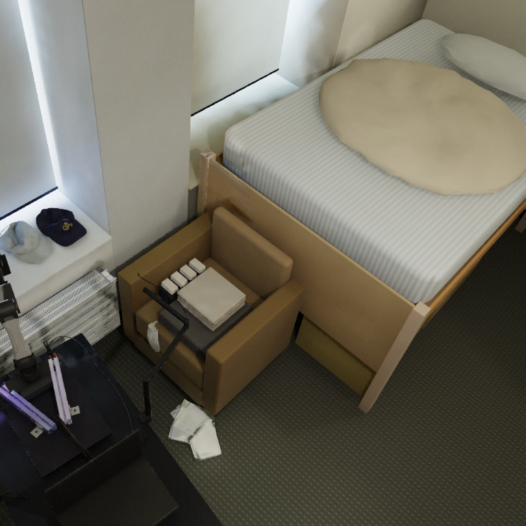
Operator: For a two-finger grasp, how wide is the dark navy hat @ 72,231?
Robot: 0.17 meters
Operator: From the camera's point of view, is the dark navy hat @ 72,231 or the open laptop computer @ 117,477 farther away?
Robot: the dark navy hat
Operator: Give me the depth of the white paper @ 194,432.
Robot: 3.21 meters
